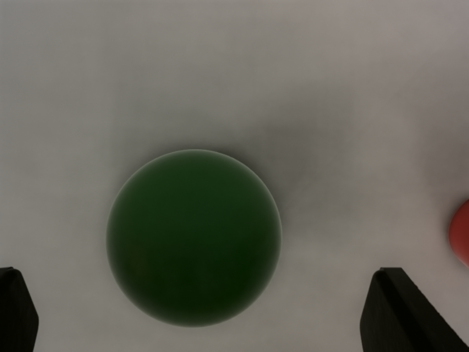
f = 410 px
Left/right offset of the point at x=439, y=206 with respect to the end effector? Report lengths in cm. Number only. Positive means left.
-7.2
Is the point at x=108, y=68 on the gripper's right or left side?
left
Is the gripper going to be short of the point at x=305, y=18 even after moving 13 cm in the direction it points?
no
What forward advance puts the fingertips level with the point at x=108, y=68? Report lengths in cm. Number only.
5.3
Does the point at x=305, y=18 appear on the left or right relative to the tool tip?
right
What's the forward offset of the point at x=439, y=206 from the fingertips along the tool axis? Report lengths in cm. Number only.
3.9
